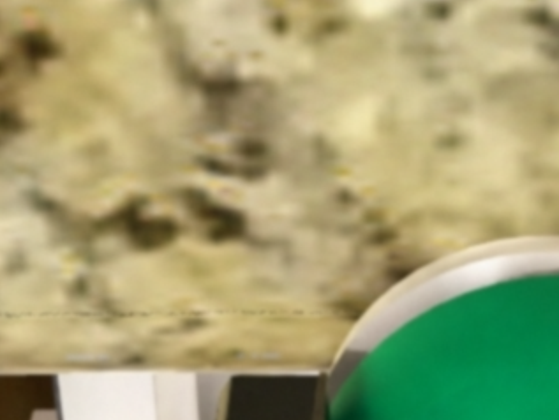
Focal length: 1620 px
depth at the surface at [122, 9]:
16.6 cm
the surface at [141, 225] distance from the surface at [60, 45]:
2.2 cm
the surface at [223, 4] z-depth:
16.5 cm
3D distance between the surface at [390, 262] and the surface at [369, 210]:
0.7 cm
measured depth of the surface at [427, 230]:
17.6 cm
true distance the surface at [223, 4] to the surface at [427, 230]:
3.4 cm
